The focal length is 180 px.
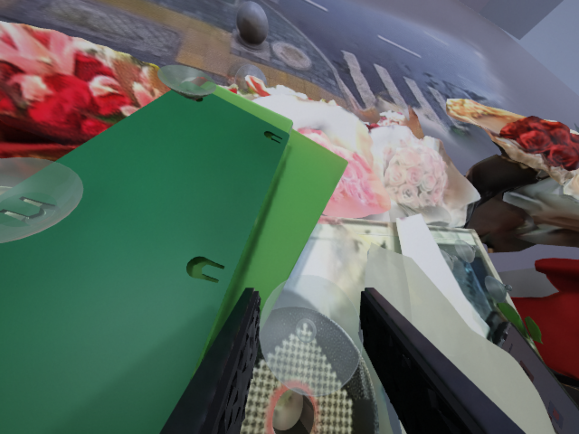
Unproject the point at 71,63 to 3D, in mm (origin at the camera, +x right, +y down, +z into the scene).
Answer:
(-402, -283, 341)

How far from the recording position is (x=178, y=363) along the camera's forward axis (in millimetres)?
75

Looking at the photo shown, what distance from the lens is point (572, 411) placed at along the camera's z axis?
243 millimetres

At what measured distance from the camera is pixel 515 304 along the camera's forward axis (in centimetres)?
60.4

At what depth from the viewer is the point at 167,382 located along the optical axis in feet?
0.235

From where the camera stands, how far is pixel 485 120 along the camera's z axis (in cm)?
70.7

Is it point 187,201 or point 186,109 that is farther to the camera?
point 186,109

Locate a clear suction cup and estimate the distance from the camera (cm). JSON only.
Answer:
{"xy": [316, 341], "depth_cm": 8.0}

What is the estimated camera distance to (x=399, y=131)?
0.646 m

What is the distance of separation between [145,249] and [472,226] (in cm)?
128.8

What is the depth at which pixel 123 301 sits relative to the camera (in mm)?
79

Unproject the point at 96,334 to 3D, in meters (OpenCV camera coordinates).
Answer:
(-0.074, 0.045, 0.071)

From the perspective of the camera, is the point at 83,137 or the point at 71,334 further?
the point at 83,137

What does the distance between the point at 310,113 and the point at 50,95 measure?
50.0cm

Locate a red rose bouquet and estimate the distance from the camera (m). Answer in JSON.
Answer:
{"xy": [521, 155], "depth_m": 0.522}

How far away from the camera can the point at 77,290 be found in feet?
0.247

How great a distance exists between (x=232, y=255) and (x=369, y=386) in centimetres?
17.7

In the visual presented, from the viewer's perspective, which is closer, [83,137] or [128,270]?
[128,270]

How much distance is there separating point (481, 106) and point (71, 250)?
4.317ft
